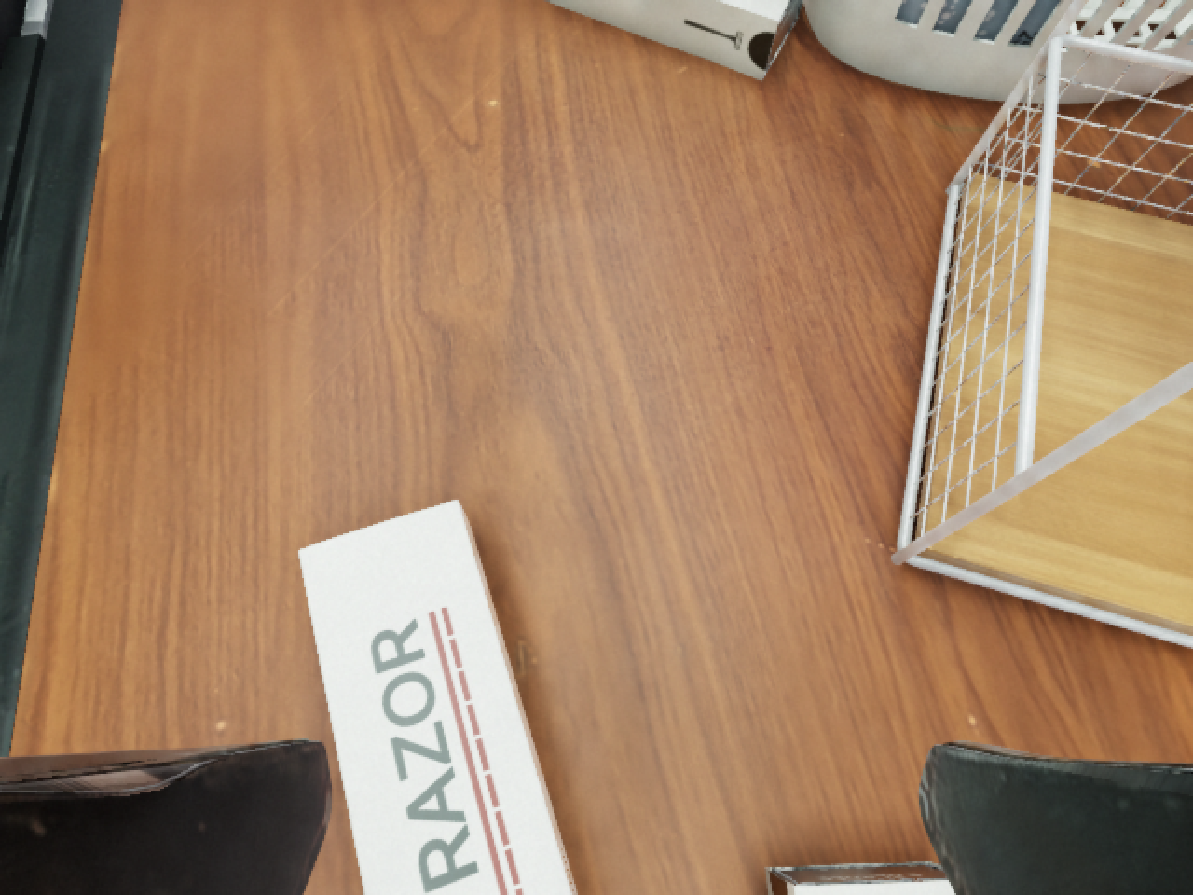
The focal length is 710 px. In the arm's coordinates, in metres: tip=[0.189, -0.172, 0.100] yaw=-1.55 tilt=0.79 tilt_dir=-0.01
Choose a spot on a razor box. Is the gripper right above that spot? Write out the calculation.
Razor box: pixel (474, 789)
Going straight down, the gripper lands at: (595, 742)
Offset right in the image ~ -0.037 m
Offset up in the image ~ -0.013 m
Image right, in the arm's axes = (cos(yaw), sin(yaw)) = (cos(-1.55), sin(-1.55)) = (0.021, -1.000)
Image up, in the arm's axes = (-sin(yaw), cos(yaw)) = (1.000, 0.021)
Move = offset right * image right + offset up * image up = -0.037 * (0.021, -1.000) + (-0.013) * (1.000, 0.021) = (-0.014, 0.037) m
Goal = tip + move = (0.189, -0.172) + (-0.014, 0.037) = (0.175, -0.135) m
Length of the move = sqrt((-0.014)**2 + 0.037**2) = 0.040 m
Lined up (within 0.02 m)? 0.040 >= 0.02, so no
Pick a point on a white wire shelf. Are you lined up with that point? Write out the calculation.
White wire shelf: pixel (1078, 448)
Going straight down, the gripper lands at: (595, 742)
Offset right in the image ~ 0.118 m
Offset up in the image ~ 0.067 m
Image right, in the arm's axes = (cos(yaw), sin(yaw)) = (cos(-1.55), sin(-1.55)) = (0.021, -1.000)
Image up, in the arm's axes = (-sin(yaw), cos(yaw)) = (1.000, 0.021)
Move = offset right * image right + offset up * image up = 0.118 * (0.021, -1.000) + 0.067 * (1.000, 0.021) = (0.069, -0.117) m
Goal = tip + move = (0.189, -0.172) + (0.069, -0.117) = (0.258, -0.289) m
Length of the move = sqrt(0.069**2 + (-0.117)**2) = 0.136 m
Lined up (within 0.02 m)? 0.136 >= 0.02, so no
